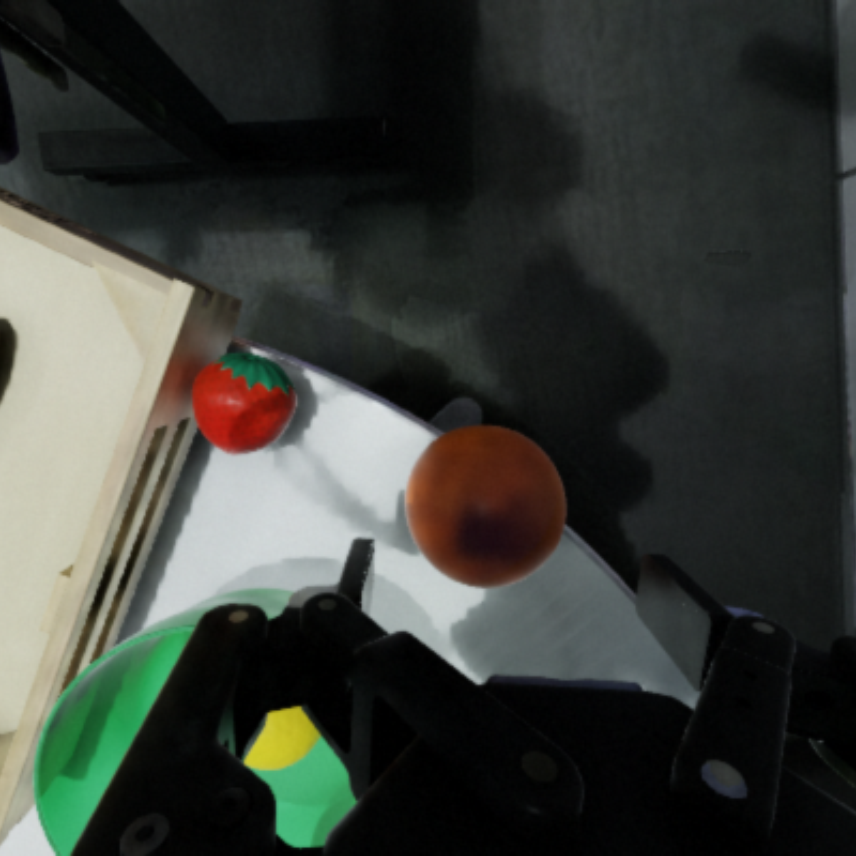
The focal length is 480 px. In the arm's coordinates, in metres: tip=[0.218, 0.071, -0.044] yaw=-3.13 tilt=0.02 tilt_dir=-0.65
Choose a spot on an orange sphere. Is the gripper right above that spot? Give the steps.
Orange sphere: pixel (510, 506)
Where the gripper would land: (494, 539)
Gap right in the image ≈ 0.005 m
Gap up in the image ≈ 0.013 m
Image right, in the arm's axes = (cos(yaw), sin(yaw)) = (cos(-3.13), sin(-3.13)) = (-1.000, -0.012)
Image up, in the arm's axes = (-sin(yaw), cos(yaw)) = (0.012, -1.000)
Move = gap right * image right + gap up * image up = 0.005 * (-1.000, -0.012) + 0.013 * (0.012, -1.000) = (-0.005, -0.013) m
Goal = tip + move = (0.218, 0.071) + (-0.005, -0.013) = (0.213, 0.058) m
Length of the move = sqrt((-0.005)^2 + (-0.013)^2) = 0.014 m
Lined up (within 0.02 m)? 0.014 < 0.02, so yes
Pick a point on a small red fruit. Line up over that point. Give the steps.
Small red fruit: pixel (232, 416)
Where the gripper would land: (494, 539)
Gap right in the image ≈ -0.111 m
Gap up in the image ≈ 0.036 m
Image right, in the arm's axes = (cos(yaw), sin(yaw)) = (cos(-3.13), sin(-3.13)) = (-1.000, -0.012)
Image up, in the arm's axes = (-sin(yaw), cos(yaw)) = (0.012, -1.000)
Move = gap right * image right + gap up * image up = -0.111 * (-1.000, -0.012) + 0.036 * (0.012, -1.000) = (0.111, -0.035) m
Goal = tip + move = (0.218, 0.071) + (0.111, -0.035) = (0.329, 0.036) m
Length of the move = sqrt(0.111^2 + (-0.035)^2) = 0.116 m
Lined up to begin with (within 0.02 m)? 0.116 >= 0.02, so no
